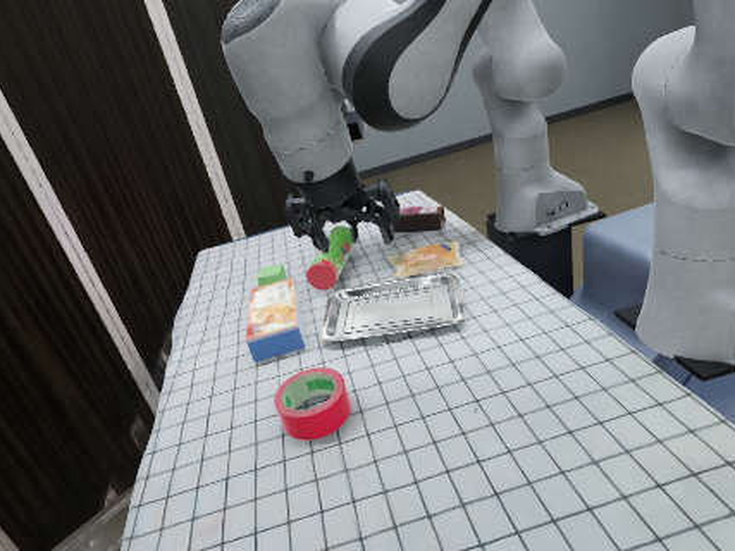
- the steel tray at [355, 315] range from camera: 91.1 centimeters
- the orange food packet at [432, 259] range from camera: 101.0 centimeters
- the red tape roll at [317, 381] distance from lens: 71.9 centimeters
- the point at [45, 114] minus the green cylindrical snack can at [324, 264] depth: 22.5 centimeters
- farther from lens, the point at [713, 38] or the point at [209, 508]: the point at [209, 508]
